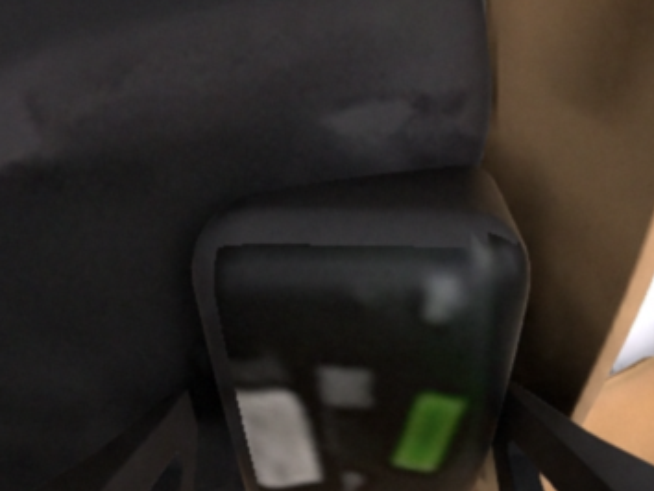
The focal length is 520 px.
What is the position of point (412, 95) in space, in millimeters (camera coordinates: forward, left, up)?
(84, -14, 25)

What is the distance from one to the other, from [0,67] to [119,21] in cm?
1.8

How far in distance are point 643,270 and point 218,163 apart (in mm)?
68

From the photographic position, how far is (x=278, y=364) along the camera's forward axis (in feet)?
0.293

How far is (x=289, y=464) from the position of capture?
10.4cm

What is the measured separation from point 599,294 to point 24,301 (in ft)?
0.330

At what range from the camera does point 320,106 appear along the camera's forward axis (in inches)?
3.16

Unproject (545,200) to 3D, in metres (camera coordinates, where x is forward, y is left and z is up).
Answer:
(0.088, -0.039, 0.009)

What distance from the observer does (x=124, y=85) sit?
7.0 centimetres

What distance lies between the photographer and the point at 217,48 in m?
0.071

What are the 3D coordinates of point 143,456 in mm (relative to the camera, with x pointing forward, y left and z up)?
(82, 32, -36)

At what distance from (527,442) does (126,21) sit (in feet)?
0.324

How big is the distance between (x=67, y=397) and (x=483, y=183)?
0.097 meters

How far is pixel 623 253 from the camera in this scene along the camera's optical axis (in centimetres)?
7.1

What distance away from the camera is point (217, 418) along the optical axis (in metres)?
0.122

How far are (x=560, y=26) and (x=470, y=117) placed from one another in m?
0.025

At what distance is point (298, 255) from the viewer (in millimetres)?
80

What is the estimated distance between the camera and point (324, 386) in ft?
0.298
